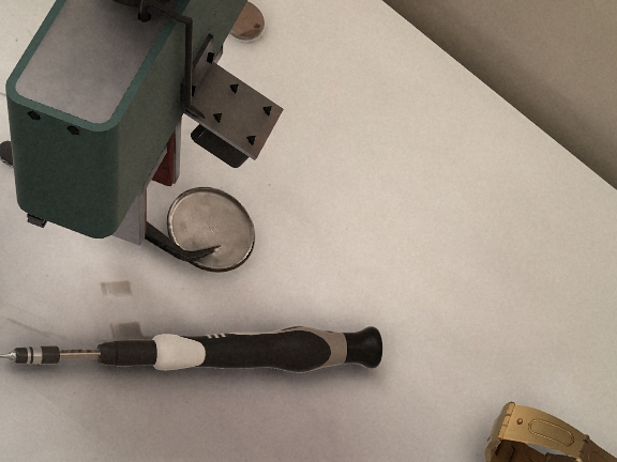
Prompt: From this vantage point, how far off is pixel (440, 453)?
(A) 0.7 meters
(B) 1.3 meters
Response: (B) 1.3 meters

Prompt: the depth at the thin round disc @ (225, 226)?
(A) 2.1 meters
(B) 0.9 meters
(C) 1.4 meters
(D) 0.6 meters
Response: (C) 1.4 meters

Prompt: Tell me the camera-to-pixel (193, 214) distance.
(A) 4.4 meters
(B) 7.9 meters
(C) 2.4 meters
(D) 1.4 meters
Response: (D) 1.4 meters

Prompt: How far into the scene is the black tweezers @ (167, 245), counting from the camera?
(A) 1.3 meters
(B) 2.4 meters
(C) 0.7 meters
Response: (A) 1.3 meters

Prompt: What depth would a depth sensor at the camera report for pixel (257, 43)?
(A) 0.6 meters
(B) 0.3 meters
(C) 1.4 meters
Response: (C) 1.4 meters

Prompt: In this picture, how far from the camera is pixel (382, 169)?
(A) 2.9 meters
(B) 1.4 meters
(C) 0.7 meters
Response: (B) 1.4 meters

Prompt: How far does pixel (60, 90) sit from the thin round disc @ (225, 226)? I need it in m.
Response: 0.2 meters

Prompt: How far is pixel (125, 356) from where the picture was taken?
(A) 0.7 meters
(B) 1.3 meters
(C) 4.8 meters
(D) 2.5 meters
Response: (B) 1.3 meters

